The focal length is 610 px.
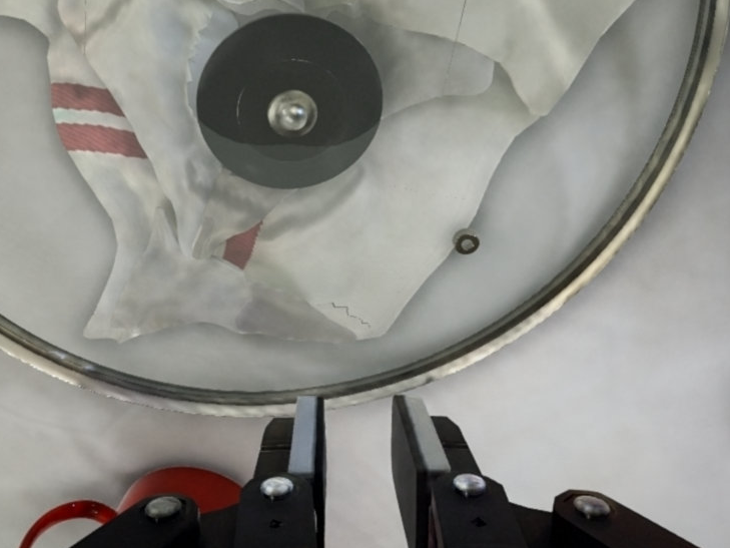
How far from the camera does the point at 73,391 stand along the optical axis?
28.4 centimetres

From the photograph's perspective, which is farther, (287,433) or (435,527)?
(287,433)

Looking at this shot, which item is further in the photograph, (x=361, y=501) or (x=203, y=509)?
(x=361, y=501)

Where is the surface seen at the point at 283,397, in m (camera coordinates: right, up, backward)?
(-0.035, -0.052, -0.258)

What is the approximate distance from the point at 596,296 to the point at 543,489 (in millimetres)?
101

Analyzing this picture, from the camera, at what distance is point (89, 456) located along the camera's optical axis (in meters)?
0.300

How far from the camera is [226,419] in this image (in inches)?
11.23

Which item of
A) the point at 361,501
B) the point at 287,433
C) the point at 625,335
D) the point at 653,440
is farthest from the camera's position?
the point at 361,501

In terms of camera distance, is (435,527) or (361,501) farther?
(361,501)

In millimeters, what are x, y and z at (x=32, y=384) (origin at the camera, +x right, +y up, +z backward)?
(-161, -53, -284)

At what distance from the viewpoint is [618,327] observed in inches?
10.02

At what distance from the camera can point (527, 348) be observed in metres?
0.261

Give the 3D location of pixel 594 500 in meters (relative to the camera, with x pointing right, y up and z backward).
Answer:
(0.036, -0.036, -0.100)

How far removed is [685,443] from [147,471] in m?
0.251

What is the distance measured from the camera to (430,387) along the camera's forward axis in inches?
10.69

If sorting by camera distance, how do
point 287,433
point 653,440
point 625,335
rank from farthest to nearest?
1. point 653,440
2. point 625,335
3. point 287,433

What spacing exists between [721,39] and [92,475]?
1.045ft

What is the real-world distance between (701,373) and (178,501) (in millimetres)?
234

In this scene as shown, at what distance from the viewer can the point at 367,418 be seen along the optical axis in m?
0.280

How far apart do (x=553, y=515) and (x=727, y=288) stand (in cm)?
18.4

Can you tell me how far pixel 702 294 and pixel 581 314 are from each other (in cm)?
4.5

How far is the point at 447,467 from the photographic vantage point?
113 millimetres

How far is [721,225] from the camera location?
235 mm
